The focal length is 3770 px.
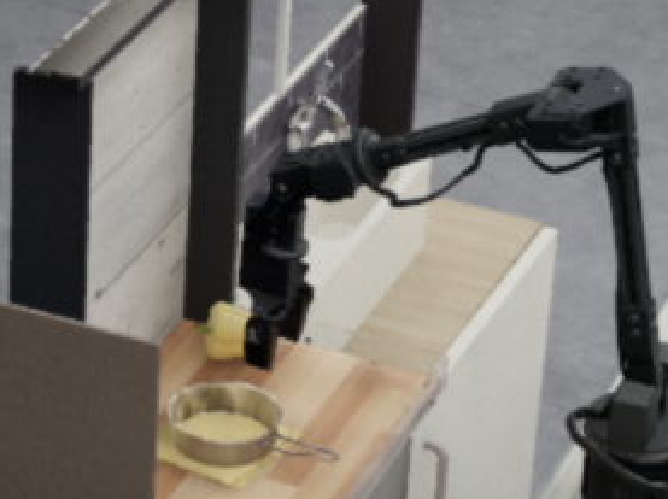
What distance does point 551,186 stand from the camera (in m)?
4.84

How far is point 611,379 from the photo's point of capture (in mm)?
4433

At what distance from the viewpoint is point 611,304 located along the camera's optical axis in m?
4.59

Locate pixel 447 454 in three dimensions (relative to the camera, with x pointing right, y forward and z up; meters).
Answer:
(0.106, 3.532, -0.192)

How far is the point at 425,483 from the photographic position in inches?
140.63

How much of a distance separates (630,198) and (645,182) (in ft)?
5.99

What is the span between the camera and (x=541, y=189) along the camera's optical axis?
483.5 cm

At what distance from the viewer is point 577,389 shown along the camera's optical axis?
4.41 metres

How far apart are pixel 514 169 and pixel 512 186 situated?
0.05m

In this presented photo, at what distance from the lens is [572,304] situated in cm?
458.1

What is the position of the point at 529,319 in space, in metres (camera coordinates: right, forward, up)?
(0.196, 3.790, -0.070)

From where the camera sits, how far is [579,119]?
299.2cm
